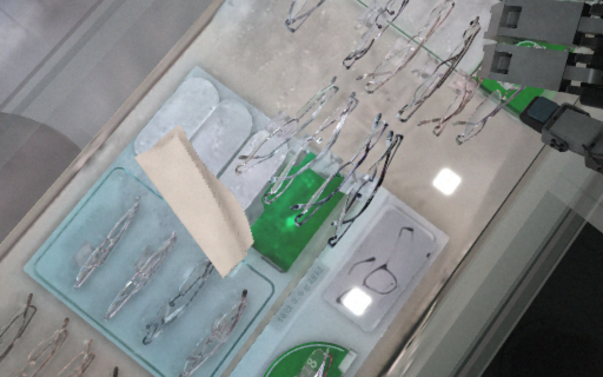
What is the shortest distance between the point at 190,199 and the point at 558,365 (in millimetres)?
665

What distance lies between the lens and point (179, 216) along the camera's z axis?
558 millimetres

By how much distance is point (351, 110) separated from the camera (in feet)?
1.901

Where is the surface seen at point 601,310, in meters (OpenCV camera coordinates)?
(0.577, 0.235, 1.094)

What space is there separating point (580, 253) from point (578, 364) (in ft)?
1.097

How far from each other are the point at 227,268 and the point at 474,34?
352mm

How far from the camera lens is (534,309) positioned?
3.577 ft

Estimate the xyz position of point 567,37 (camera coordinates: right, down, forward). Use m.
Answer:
(0.175, -0.100, 0.374)

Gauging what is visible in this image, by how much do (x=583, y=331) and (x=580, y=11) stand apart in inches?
35.13

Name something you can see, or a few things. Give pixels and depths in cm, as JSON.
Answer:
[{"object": "dark folded eyeglasses", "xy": [430, 65], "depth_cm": 59.8}, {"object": "beige cleaning cloth", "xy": [166, 173], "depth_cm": 56.1}, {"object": "black frame eyeglasses", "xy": [359, 186], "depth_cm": 57.3}]

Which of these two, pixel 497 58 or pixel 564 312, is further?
pixel 564 312

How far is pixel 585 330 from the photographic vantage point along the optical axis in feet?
3.564

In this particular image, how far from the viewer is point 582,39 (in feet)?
1.214

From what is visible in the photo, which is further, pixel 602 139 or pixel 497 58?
pixel 602 139

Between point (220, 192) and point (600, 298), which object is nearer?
point (220, 192)

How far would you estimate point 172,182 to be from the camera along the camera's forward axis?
560 millimetres

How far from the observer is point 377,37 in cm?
59.5

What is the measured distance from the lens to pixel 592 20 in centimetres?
36.2
